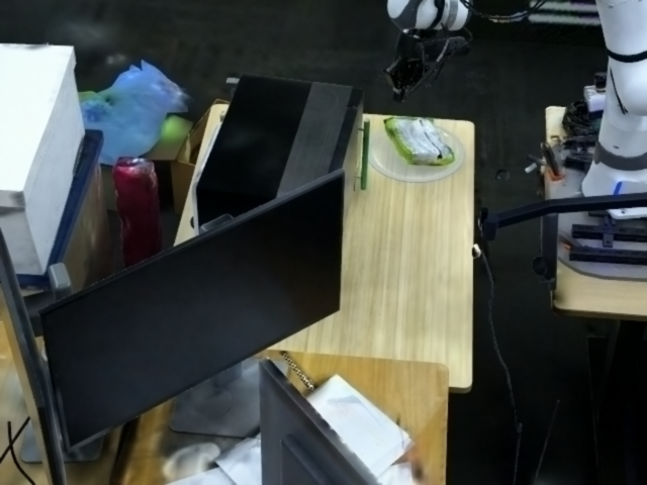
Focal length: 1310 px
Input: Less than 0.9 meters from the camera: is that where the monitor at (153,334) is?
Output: No
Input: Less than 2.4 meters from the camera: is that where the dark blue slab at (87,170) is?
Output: No
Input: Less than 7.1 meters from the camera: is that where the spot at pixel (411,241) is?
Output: Yes
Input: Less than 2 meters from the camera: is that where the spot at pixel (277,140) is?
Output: No
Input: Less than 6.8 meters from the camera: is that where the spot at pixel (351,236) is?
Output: Yes
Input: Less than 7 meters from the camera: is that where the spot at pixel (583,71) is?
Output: Yes
